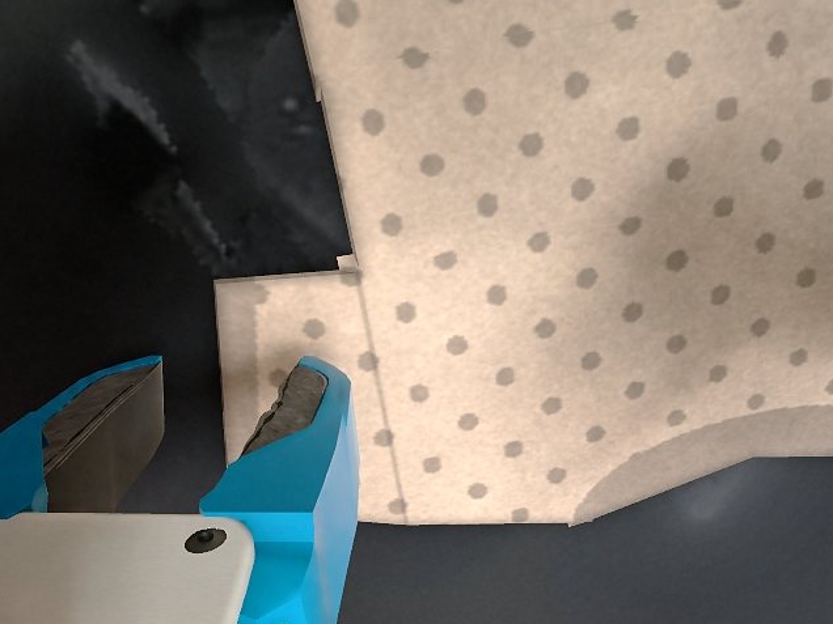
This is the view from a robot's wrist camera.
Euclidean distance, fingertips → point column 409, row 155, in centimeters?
The Euclidean distance from the gripper fingertips to point column 409, row 155 is 10.0 centimeters.
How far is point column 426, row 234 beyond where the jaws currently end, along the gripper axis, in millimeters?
Counting only the direction the gripper points, point column 426, row 234 is ahead of the jaw tips by 29 millimeters.
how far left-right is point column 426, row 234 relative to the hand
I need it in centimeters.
The left-right offset of point column 426, row 234 with respect to the end effector is 6.6 centimeters right.
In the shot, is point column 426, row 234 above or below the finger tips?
In the shot, point column 426, row 234 is above the finger tips.
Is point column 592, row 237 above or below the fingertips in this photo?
In the photo, point column 592, row 237 is above the fingertips.
